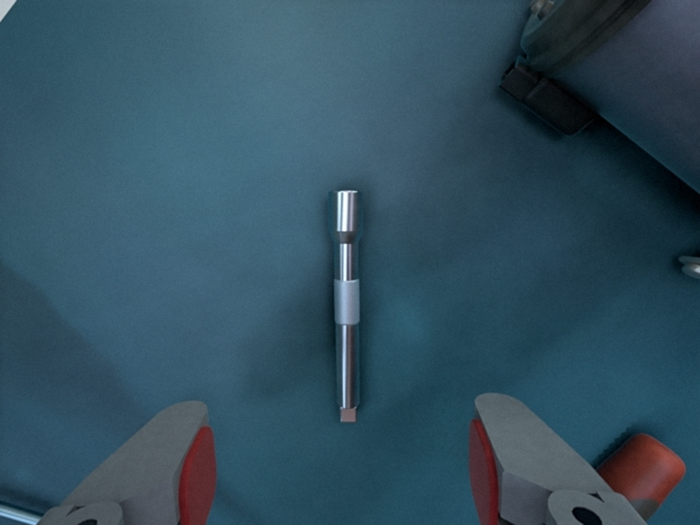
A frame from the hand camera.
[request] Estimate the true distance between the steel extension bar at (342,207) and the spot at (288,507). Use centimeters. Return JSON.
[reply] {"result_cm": 18.4}
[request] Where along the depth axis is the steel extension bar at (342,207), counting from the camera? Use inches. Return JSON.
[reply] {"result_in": 6.1}
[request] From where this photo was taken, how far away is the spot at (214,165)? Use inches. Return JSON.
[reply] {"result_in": 6.6}
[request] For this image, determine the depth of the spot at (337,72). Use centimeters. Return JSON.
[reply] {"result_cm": 16.1}
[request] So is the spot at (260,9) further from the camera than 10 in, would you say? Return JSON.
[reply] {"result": false}
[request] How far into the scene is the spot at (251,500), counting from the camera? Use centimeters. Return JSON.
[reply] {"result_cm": 19.4}
